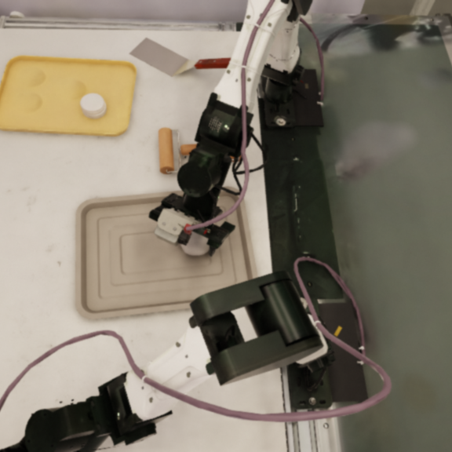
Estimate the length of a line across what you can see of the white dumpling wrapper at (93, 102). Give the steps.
Actual span ≈ 5.5 cm
Opposite edges: (80, 102), (104, 102)
Apparent span = 104 − 80 = 24 px
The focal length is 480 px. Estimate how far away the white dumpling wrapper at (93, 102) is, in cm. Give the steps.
Distance from the camera = focal length × actual span ÷ apparent span = 480 × 5.5 ÷ 24 = 110.0 cm
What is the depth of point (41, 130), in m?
1.06
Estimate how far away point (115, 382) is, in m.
0.63
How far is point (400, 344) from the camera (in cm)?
89.4
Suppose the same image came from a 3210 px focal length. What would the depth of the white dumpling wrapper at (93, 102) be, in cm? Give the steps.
Distance from the camera = focal length × actual span ÷ apparent span = 3210 × 5.5 ÷ 24 = 735.6 cm
